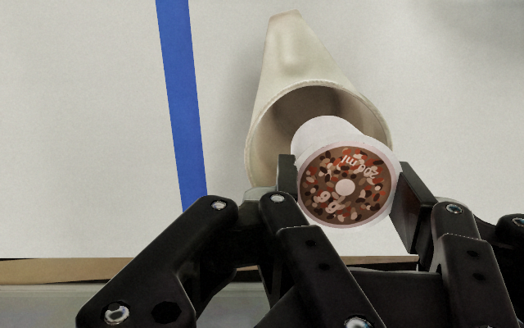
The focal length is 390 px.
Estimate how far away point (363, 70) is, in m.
0.293
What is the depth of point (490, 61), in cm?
28.7
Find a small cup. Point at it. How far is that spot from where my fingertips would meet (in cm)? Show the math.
Where the fingertips would meet: at (339, 176), depth ≈ 17.2 cm
Small cup: at (336, 156), depth ≈ 15.2 cm
Ahead = object depth - fingertip depth = 15.2 - 17.2 = -2.0 cm
Right of the fingertips ≈ -0.5 cm
Down from the fingertips ≈ -0.9 cm
Distance = √(ahead² + right² + down²) = √((-2.0)² + (-0.5)² + (-0.9)²) = 2.2 cm
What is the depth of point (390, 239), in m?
0.349
